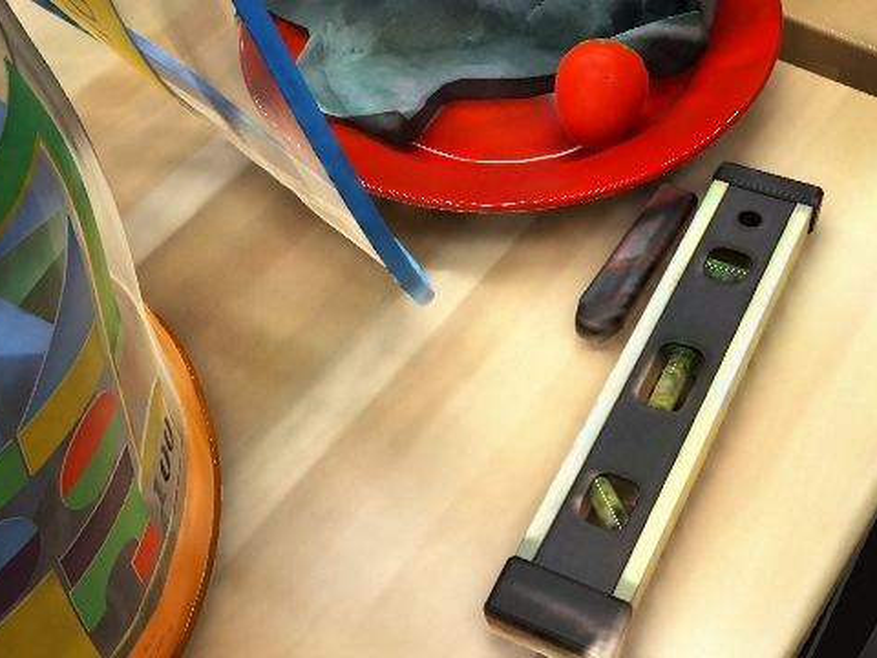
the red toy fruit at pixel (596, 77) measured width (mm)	40
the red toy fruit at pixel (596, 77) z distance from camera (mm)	474
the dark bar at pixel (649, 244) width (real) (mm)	20
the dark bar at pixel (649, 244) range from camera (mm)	459
